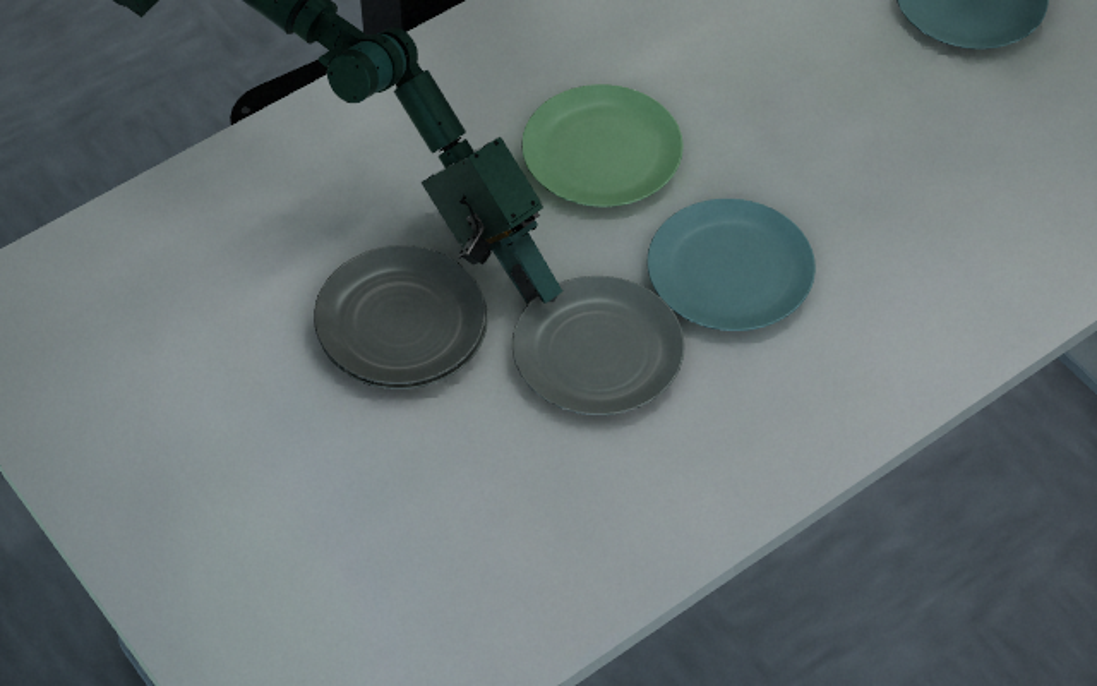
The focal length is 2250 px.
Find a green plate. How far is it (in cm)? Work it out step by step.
Position in the image: (643, 143)
Edges: (521, 145), (683, 145)
Apparent size = 683 - 521 = 162 px
Actual size ≈ 18.5 cm
Distance from the camera = focal length × actual size / apparent size = 2250 × 18.5 / 162 = 256.9 cm
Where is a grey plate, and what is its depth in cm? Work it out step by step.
Position in the image: (595, 350)
Edges: (512, 345), (683, 345)
Apparent size = 683 - 512 = 171 px
Actual size ≈ 18.1 cm
Distance from the camera = focal length × actual size / apparent size = 2250 × 18.1 / 171 = 238.2 cm
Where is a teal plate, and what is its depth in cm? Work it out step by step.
Position in the image: (749, 271)
Edges: (647, 264), (815, 264)
Apparent size = 815 - 647 = 168 px
Actual size ≈ 18.3 cm
Distance from the camera = focal length × actual size / apparent size = 2250 × 18.3 / 168 = 245.1 cm
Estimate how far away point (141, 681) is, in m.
3.02
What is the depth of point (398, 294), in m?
2.43
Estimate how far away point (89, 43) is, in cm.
371.2
